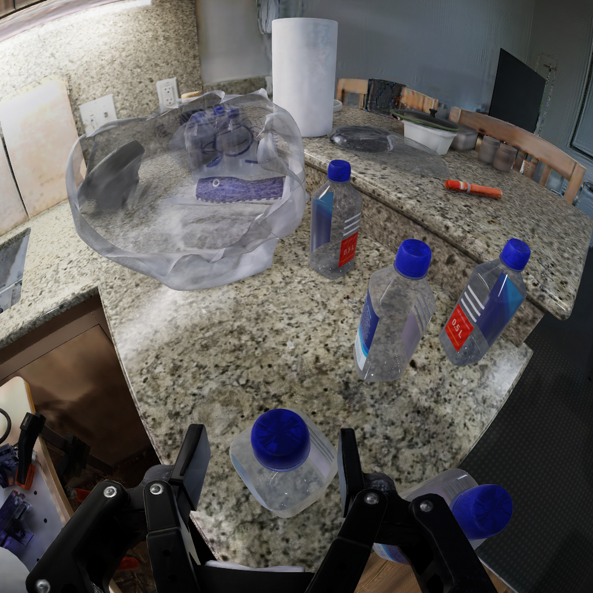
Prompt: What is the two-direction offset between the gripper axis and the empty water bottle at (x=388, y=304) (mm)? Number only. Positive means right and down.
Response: 93, -23

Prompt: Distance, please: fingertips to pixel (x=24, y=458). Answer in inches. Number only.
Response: 14.5

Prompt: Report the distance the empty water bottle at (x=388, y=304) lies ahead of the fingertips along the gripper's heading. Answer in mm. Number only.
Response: 134

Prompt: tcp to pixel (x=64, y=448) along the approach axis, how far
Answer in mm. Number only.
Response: 130

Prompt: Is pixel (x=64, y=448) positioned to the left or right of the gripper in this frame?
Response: left

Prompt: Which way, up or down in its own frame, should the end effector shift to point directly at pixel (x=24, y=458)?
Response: down

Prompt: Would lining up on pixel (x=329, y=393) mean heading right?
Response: Yes

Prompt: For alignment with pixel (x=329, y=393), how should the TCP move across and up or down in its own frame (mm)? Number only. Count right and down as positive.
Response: 51, 104

